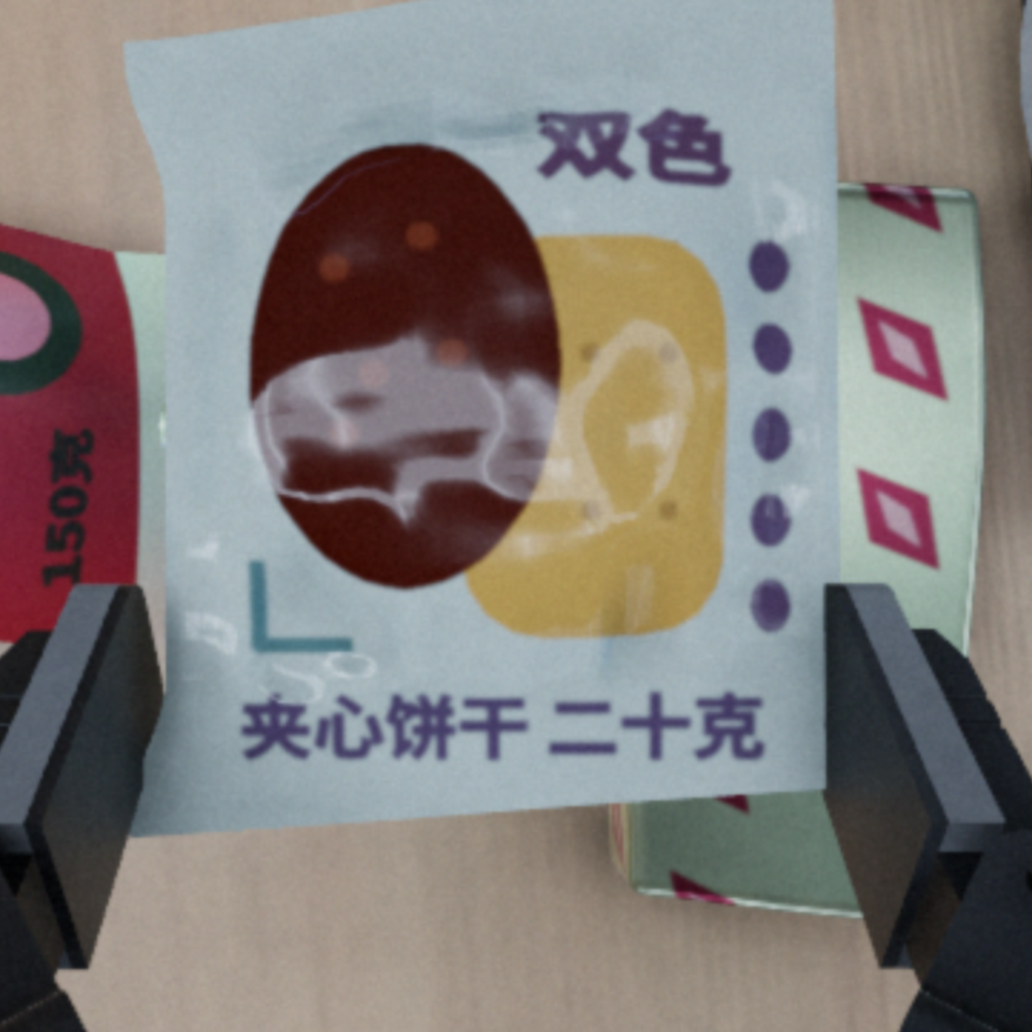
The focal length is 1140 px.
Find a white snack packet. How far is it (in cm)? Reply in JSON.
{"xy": [370, 210], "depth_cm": 12.7}
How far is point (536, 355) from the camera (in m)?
0.13
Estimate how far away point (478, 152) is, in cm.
12.7
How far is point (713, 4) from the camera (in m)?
0.13
